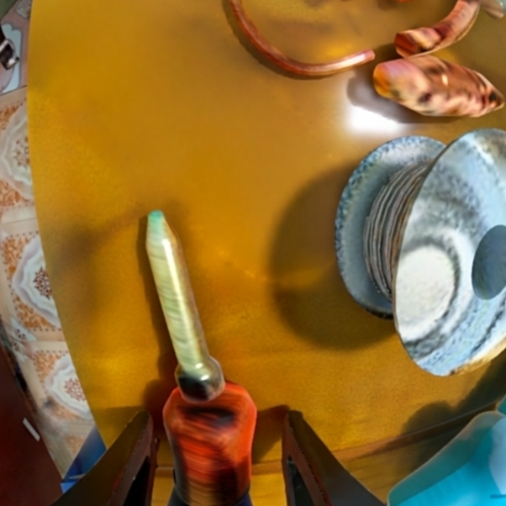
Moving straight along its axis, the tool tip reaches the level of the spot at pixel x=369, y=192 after 0.5 inches.
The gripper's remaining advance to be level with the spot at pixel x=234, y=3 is 0.7 inches.
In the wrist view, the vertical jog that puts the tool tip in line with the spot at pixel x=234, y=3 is 4.7 inches up.
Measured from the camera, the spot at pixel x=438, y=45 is 1.9 inches away.
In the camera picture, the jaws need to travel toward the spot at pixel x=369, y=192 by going up.
